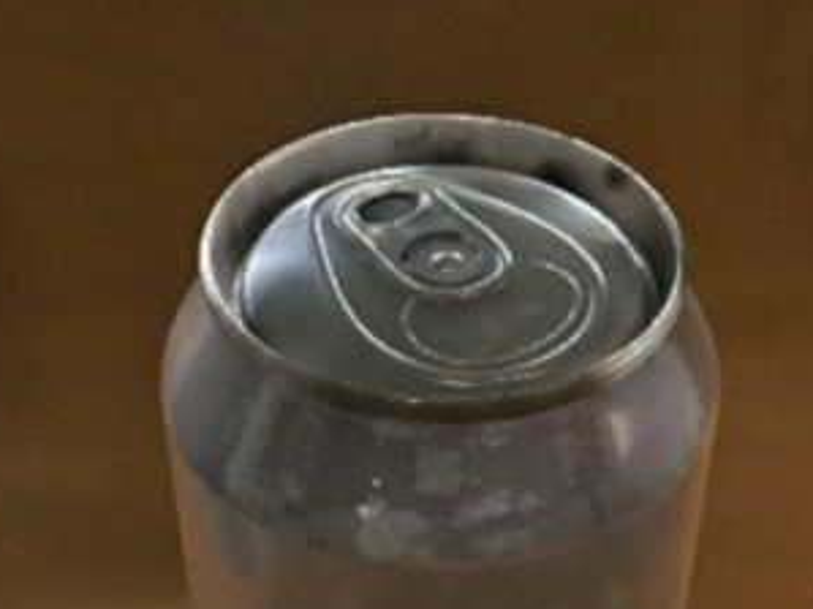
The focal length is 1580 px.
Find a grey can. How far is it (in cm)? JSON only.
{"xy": [409, 496], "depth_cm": 16.2}
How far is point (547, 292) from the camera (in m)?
0.178
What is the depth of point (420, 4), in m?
0.244
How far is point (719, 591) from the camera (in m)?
0.293
